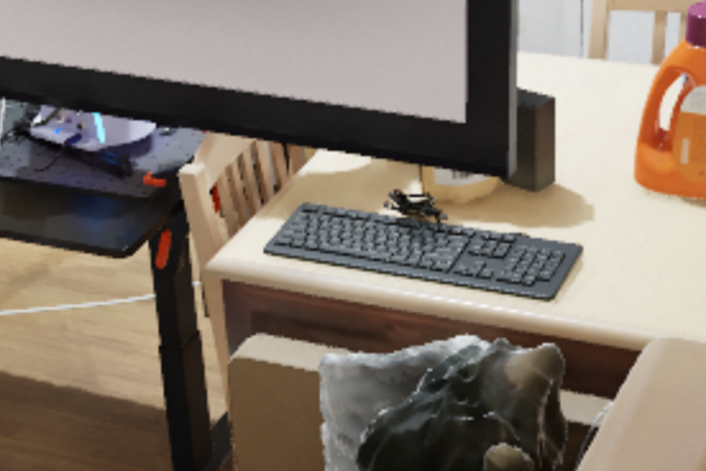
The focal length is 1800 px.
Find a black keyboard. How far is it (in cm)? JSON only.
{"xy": [451, 262], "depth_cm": 260.7}
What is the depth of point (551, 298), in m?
2.509
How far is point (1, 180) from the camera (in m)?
3.126
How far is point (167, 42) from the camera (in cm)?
163.9
